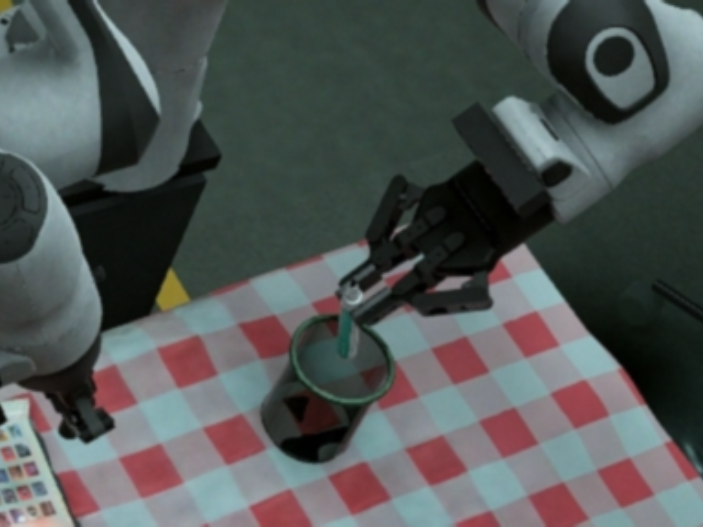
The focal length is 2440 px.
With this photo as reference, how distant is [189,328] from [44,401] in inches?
6.13

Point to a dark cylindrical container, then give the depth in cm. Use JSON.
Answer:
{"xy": [302, 412], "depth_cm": 199.4}

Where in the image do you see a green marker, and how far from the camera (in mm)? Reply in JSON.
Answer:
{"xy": [350, 346], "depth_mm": 1953}

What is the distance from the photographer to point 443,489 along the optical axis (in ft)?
6.778

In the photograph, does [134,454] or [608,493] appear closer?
[134,454]

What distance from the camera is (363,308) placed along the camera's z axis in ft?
6.217

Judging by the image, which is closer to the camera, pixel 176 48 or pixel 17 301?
pixel 17 301

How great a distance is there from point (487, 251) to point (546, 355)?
32.5cm

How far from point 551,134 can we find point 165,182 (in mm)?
465

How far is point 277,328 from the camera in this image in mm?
2110

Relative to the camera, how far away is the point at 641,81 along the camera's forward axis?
1.825 meters

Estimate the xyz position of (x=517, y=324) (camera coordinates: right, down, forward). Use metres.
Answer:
(0.149, 0.055, 2.200)

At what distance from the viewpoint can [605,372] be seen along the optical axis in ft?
7.210

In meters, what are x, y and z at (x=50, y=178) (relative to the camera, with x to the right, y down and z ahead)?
(-0.197, -0.056, 1.596)

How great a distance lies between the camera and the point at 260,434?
2035 mm

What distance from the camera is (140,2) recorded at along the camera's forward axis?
1.982 m

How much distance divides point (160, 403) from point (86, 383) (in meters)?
0.325

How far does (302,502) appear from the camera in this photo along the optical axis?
6.583 feet
